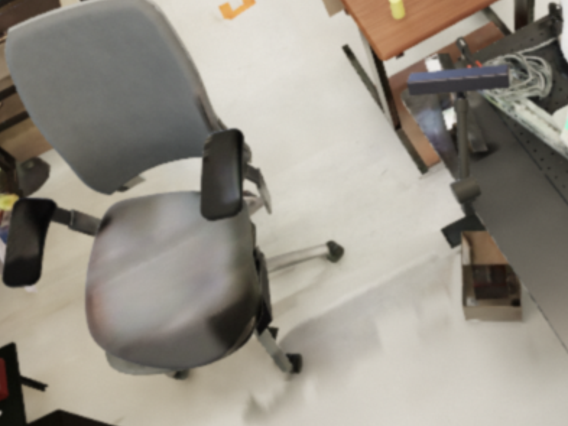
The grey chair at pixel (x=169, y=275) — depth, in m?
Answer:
approximately 1.77 m
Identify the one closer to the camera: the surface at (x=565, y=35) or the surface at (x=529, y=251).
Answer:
the surface at (x=565, y=35)
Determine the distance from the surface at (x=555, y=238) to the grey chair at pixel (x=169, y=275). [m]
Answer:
approximately 0.95 m
